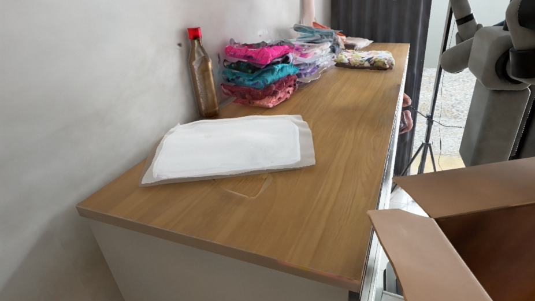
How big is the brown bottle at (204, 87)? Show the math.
Real size ≈ 19.8 cm
Edges: (195, 39), (210, 117)
Apparent size = √((210 - 195)² + (117 - 39)²) = 79 px
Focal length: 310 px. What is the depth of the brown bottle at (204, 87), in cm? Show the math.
Depth = focal length × real size / apparent size = 310 × 19.8 / 79 = 77.7 cm
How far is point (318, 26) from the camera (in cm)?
136.5
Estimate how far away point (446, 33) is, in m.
1.693
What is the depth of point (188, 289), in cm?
53.3
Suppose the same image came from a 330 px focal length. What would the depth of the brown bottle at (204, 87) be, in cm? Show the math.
Depth = focal length × real size / apparent size = 330 × 19.8 / 79 = 82.7 cm
